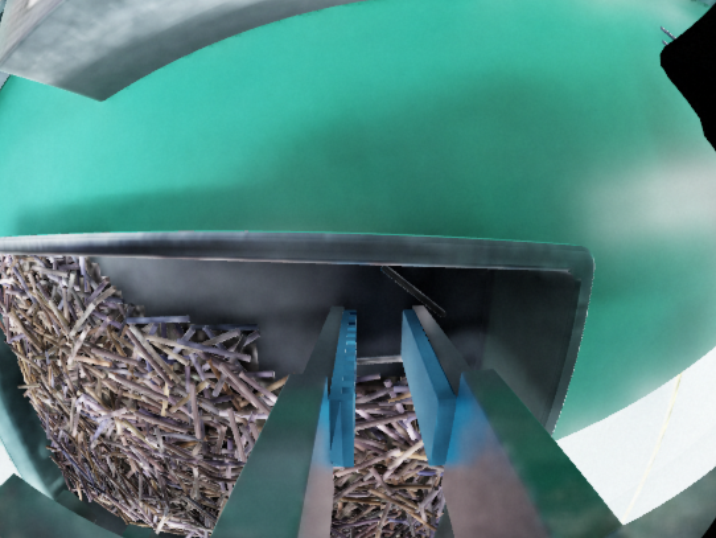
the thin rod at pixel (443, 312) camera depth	95 mm
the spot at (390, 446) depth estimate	105 mm
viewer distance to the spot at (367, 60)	86 mm
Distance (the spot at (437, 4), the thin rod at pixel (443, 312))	103 mm
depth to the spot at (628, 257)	96 mm
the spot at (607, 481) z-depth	1073 mm
